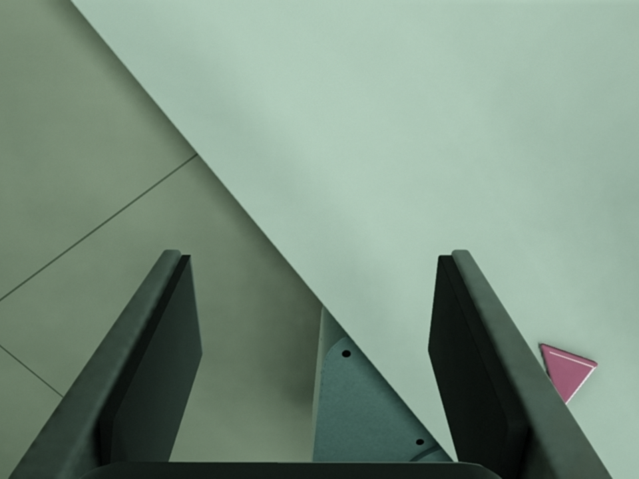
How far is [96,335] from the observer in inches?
44.78

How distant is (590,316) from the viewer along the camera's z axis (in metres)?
0.22

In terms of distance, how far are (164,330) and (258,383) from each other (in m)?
1.14

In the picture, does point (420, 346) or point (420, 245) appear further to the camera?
point (420, 346)

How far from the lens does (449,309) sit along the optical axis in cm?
11.0

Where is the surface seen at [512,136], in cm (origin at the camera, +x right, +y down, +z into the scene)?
(6.9, -3.7, 18.7)

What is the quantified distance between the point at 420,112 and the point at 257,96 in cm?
5.7

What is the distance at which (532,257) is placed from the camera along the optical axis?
0.21 metres

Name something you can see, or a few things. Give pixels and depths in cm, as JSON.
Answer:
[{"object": "pink tangram small triangle", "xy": [566, 378], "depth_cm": 23.1}]

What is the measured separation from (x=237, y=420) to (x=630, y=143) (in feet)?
3.92

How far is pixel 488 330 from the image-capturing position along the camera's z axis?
0.09 m

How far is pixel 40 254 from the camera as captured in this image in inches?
41.29

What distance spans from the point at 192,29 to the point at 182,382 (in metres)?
0.12

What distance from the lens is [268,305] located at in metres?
1.10

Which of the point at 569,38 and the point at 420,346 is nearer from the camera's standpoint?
the point at 569,38

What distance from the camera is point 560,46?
0.17 meters

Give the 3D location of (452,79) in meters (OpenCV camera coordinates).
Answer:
(0.045, -0.054, 0.178)
